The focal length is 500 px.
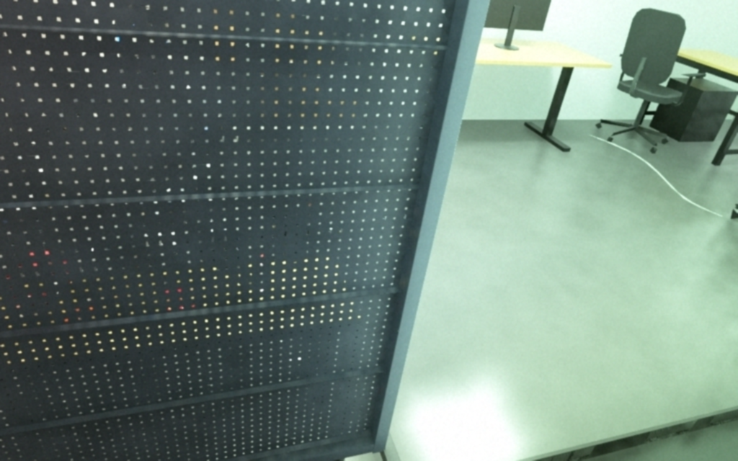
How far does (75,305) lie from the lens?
99.7cm

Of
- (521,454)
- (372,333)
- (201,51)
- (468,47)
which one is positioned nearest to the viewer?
(201,51)

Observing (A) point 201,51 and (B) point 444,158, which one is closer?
(A) point 201,51

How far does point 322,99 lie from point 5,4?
0.476 metres

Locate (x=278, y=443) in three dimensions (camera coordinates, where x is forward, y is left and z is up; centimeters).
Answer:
(145.4, 26.1, -61.4)

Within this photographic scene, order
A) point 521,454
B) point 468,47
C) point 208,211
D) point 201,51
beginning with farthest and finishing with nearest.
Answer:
point 521,454 → point 208,211 → point 468,47 → point 201,51

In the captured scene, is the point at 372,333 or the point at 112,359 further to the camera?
the point at 372,333

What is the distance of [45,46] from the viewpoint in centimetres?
73.8

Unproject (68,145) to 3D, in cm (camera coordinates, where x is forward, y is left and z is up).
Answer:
(82.5, 49.2, 13.9)

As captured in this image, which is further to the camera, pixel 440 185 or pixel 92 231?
pixel 440 185

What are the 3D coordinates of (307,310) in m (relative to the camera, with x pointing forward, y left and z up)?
(1.194, 0.146, -0.190)

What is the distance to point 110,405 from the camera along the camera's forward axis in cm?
117.5

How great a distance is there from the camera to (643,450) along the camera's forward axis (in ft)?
5.933

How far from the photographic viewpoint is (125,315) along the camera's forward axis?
104.5 cm

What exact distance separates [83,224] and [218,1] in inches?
18.24

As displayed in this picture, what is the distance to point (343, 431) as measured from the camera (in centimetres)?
152.0

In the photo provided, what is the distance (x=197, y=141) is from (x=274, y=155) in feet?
0.455

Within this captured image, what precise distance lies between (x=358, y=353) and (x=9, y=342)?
2.525 feet

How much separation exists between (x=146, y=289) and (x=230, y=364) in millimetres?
302

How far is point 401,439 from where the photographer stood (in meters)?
1.735

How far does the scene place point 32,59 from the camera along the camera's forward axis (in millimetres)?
742

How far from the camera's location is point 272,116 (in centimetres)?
90.1

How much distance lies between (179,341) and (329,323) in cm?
34.6
